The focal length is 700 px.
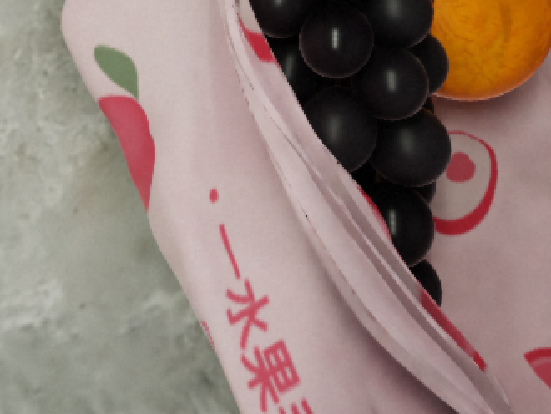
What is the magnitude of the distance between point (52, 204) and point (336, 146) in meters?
0.08

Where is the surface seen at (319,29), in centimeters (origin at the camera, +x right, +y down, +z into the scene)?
(1.1, -4.6, 18.4)

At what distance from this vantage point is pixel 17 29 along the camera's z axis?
199 mm

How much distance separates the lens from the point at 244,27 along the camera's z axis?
0.15 m

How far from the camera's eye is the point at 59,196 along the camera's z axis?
20.0 cm

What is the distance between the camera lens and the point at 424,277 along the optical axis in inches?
8.55

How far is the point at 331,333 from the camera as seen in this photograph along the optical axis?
6.63 inches

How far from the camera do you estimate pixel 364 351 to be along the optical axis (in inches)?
6.66

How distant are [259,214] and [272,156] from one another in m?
0.02

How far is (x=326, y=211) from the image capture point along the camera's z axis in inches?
5.88

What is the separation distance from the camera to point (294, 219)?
16.9cm

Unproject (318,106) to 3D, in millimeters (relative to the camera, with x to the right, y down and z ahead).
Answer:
(11, -28, 198)

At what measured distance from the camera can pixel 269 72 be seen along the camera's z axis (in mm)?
147

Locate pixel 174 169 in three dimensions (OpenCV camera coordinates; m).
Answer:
(-0.024, -0.009, 0.164)
